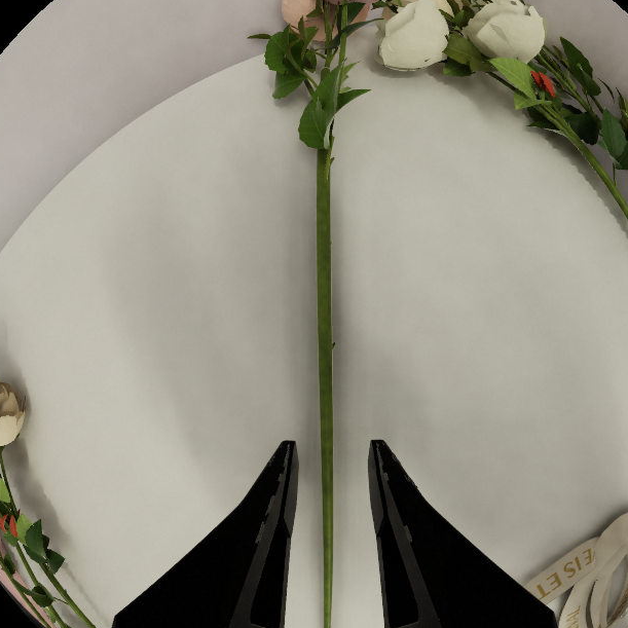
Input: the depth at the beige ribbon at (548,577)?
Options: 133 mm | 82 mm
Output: 82 mm
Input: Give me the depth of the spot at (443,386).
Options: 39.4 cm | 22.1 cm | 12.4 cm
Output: 12.4 cm
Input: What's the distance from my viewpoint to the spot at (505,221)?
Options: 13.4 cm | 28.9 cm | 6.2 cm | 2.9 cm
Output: 13.4 cm
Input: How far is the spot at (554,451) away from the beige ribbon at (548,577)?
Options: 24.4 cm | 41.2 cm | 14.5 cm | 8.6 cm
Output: 8.6 cm
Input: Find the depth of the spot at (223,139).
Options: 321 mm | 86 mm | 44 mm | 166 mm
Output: 166 mm
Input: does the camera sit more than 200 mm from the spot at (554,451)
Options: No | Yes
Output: No
